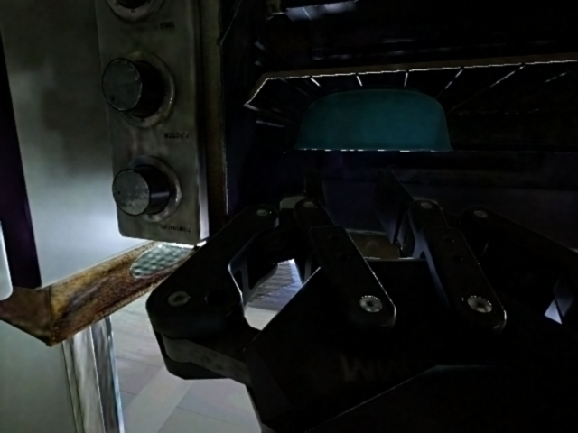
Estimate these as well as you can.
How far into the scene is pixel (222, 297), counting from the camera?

8.4 centimeters

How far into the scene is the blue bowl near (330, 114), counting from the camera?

20.2 centimeters

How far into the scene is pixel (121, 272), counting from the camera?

37.8 centimeters

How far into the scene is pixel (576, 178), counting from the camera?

36.8 centimeters

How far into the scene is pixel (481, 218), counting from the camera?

11.6 centimeters

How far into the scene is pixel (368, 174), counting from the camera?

43.9 centimeters

